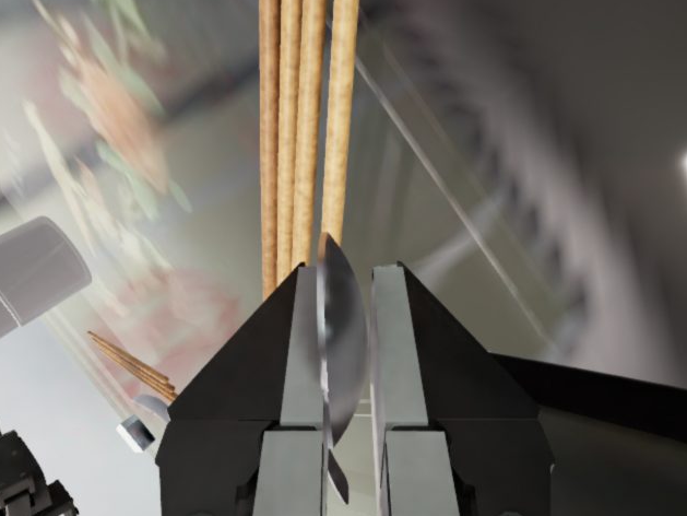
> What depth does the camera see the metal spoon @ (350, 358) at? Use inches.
It's about 3.1 in away.
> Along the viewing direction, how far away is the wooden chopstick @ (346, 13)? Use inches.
The wooden chopstick @ (346, 13) sits about 4.3 in away.
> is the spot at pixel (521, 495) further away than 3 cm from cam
Yes
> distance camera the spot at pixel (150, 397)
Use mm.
It's about 595 mm away.
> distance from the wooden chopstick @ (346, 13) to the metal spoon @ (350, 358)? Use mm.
About 78 mm.
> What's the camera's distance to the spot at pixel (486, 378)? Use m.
Approximately 0.076 m.
